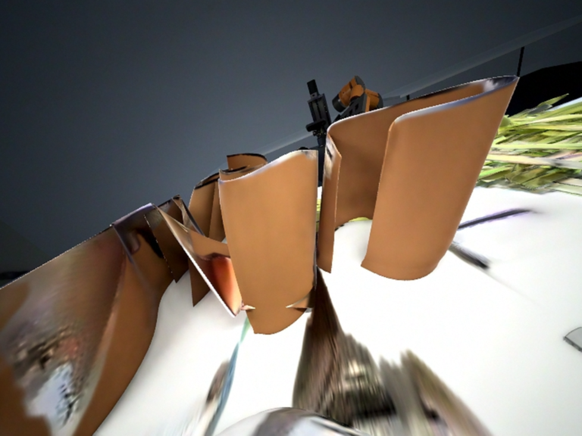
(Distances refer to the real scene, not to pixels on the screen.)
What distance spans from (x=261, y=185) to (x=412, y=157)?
0.983 ft

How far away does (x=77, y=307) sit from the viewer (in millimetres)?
415

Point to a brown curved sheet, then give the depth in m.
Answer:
[265, 227], 0.392 m

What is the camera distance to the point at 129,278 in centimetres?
51.5

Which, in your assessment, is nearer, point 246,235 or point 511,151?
point 246,235

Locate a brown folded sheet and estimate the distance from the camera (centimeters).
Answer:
[200,259], 54.1 centimeters

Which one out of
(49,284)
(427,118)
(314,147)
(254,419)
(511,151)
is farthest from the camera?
(314,147)

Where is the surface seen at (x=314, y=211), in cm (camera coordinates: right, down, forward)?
(6.4, -1.8, 51.5)

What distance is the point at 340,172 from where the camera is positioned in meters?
0.54

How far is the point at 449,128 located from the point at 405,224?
0.18 meters

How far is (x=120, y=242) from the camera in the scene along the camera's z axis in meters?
0.53

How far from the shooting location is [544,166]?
508mm

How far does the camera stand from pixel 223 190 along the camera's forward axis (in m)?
0.39

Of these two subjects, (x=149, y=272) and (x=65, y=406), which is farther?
(x=149, y=272)

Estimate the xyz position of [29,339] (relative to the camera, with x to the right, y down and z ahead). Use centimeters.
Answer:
(-51.6, 24.0, 36.6)

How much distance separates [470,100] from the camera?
10.71 inches

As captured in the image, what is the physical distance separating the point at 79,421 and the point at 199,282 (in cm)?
33.8

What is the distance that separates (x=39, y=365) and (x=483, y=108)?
903 mm

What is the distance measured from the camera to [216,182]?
757 millimetres
